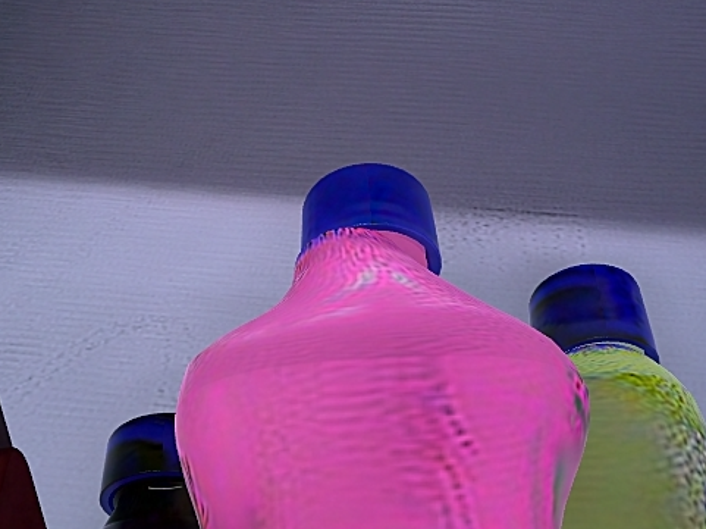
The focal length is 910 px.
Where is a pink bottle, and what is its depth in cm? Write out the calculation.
Position in the image: (413, 510)
Opposite edges: (196, 517), (563, 517)
Size in pixels = 563 - 196 = 367 px
Real size: about 6.4 cm
Distance from the camera = focal length * real size / size in pixels = 910 * 6.4 / 367 = 15.9 cm
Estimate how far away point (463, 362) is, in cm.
16.1
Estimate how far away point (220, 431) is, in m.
0.160
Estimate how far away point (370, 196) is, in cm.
19.4
